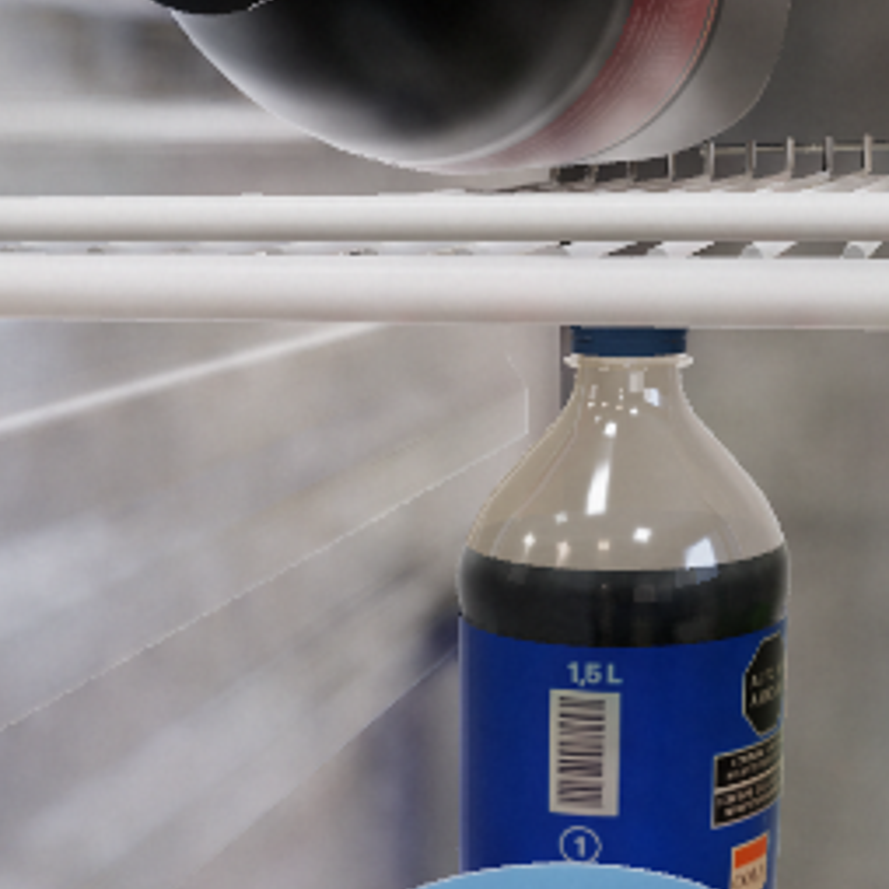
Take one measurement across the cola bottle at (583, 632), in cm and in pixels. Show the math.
True size ≈ 8.2 cm
Edges: (458, 628), (787, 641)
Apparent size = √((787 - 458)² + (641 - 628)²) = 329 px
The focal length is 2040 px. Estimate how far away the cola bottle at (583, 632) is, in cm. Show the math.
Depth = focal length · true size / apparent size = 2040 · 8.2 / 329 = 50.8 cm
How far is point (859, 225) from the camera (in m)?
0.202
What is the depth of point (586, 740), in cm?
48.6
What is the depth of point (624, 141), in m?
0.435
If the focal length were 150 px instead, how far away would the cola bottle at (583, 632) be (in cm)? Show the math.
Depth = focal length · true size / apparent size = 150 · 8.2 / 329 = 3.7 cm
